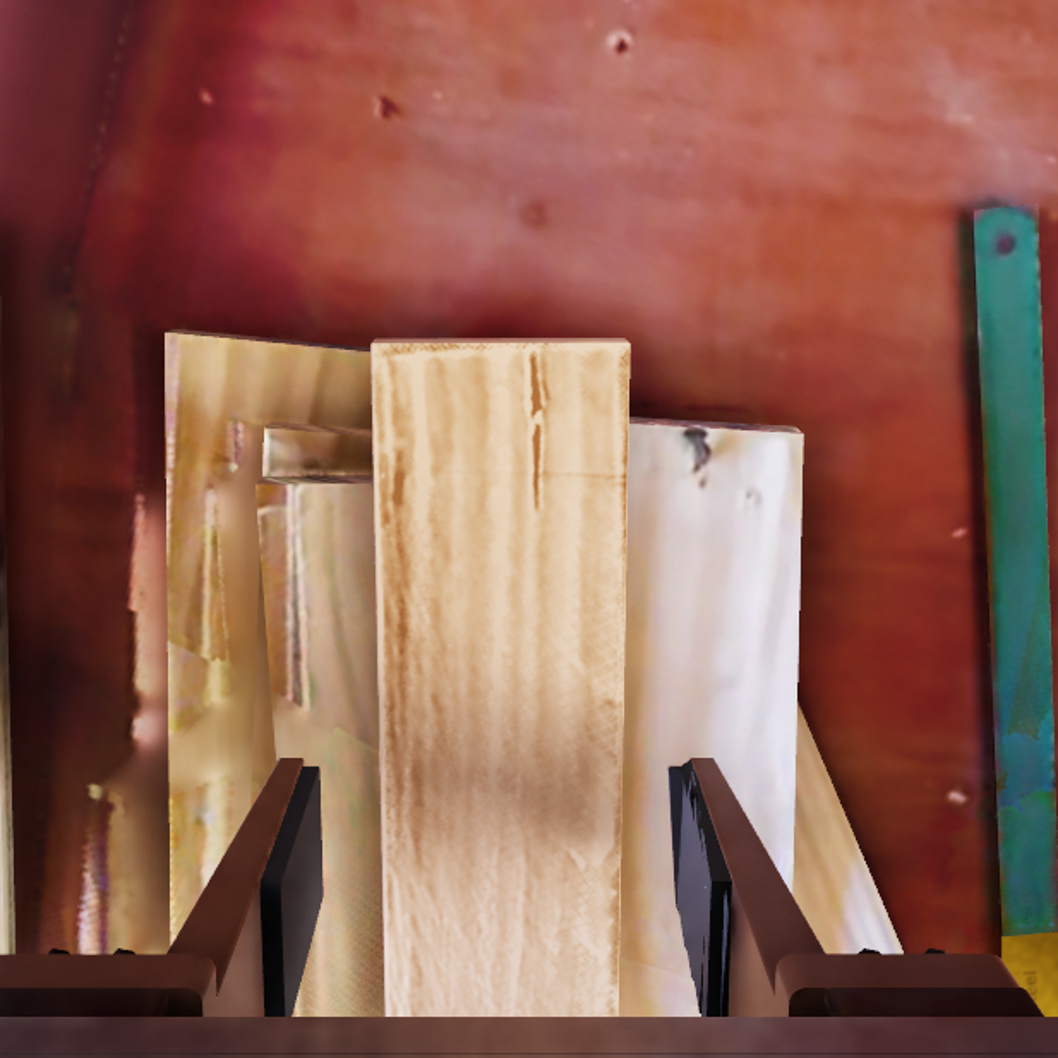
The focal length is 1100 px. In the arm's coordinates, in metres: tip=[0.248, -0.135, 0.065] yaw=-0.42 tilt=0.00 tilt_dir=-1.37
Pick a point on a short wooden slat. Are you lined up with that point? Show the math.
Short wooden slat: at (470, 491)
Going straight down, the gripper lands at: (496, 799)
Error right in the image ≈ -0.004 m
Error up in the image ≈ 0.058 m
Image right, in the arm's axes = (cos(yaw), sin(yaw)) = (cos(-0.42), sin(-0.42)) = (0.913, -0.408)
Image up, in the arm's axes = (-sin(yaw), cos(yaw)) = (0.408, 0.913)
Move = error right × image right + error up × image up = -0.004 × (0.913, -0.408) + 0.058 × (0.408, 0.913) = (0.020, 0.055) m
New position = tip + move = (0.248, -0.135) + (0.020, 0.055) = (0.268, -0.080) m
Distance to move = √(0.020² + 0.055²) = 0.059 m
Lined up (within 0.02 m)? 0.059 ≥ 0.02, so no
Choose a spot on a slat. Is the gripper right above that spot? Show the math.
Slat: at (328, 458)
Going straight down, the gripper lands at: (496, 799)
Error right in the image ≈ -0.032 m
Error up in the image ≈ 0.061 m
Image right, in the arm's axes = (cos(yaw), sin(yaw)) = (cos(-0.42), sin(-0.42)) = (0.913, -0.408)
Image up, in the arm's axes = (-sin(yaw), cos(yaw)) = (0.408, 0.913)
Move = error right × image right + error up × image up = -0.032 × (0.913, -0.408) + 0.061 × (0.408, 0.913) = (-0.004, 0.069) m
New position = tip + move = (0.248, -0.135) + (-0.004, 0.069) = (0.244, -0.066) m
Distance to move = √((-0.004)² + 0.069²) = 0.069 m
Lined up (within 0.02 m)? 0.069 ≥ 0.02, so no
